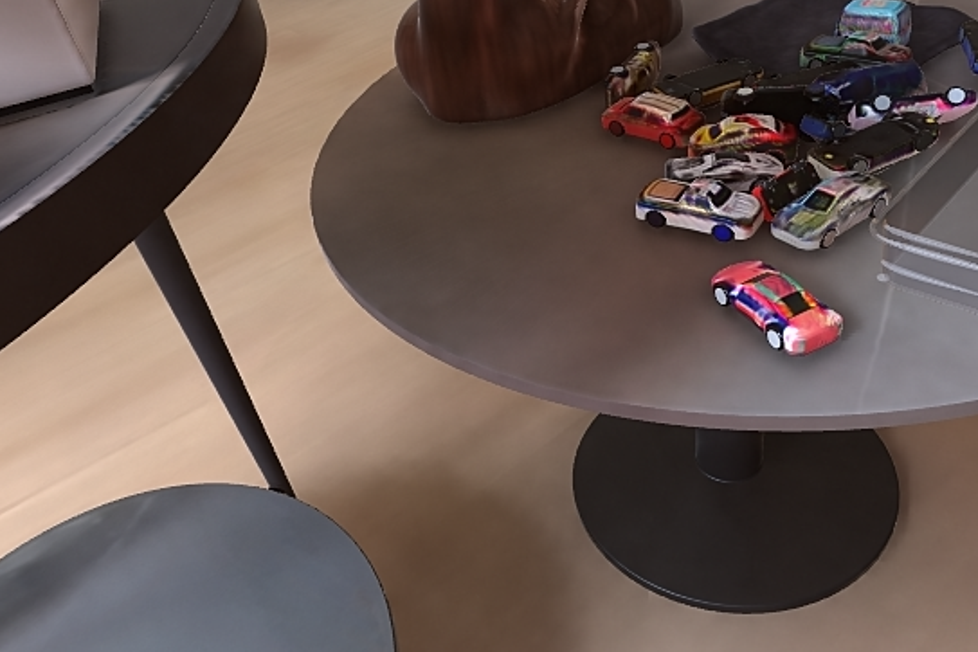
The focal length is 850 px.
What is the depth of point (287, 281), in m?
1.21
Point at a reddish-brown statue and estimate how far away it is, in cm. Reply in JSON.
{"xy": [537, 11], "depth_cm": 58.4}
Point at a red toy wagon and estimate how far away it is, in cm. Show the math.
Location: (634, 116)
Edges: (649, 140), (660, 94)
Size in pixels = √((660 - 649)² + (140 - 94)²) = 47 px
Physical size ≈ 3.0 cm
Depth = focal length · physical size / size in pixels = 850 · 3.0 / 47 = 54.3 cm
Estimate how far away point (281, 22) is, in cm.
209.1
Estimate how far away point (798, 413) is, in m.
0.36
